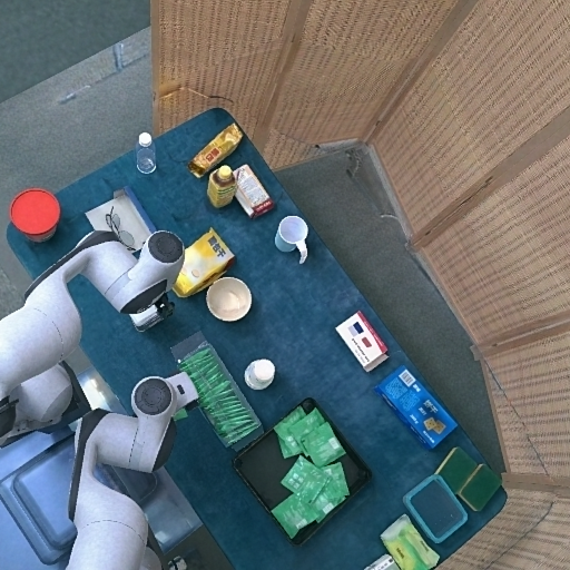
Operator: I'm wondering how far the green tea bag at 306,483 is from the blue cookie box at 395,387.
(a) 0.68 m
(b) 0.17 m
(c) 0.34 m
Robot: c
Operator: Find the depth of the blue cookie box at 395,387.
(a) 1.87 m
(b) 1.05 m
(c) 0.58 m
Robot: a
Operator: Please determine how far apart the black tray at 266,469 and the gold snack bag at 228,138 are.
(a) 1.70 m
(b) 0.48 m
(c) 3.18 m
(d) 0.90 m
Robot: d
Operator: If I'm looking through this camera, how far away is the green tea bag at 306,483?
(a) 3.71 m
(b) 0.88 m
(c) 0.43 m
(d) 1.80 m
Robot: d
